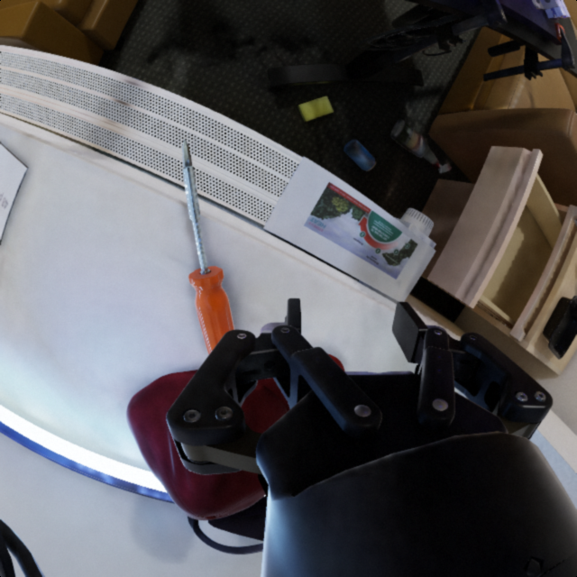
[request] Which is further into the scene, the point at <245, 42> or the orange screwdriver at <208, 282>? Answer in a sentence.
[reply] As for the point at <245, 42> and the orange screwdriver at <208, 282>, the farther away is the point at <245, 42>.
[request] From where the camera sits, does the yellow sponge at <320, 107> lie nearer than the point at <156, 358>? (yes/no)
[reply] No.
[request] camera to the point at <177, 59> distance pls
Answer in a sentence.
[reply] The point at <177, 59> lies at roughly 0.694 m from the camera.
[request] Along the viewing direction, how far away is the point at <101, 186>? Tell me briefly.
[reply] The point at <101, 186> is at a depth of 0.189 m.
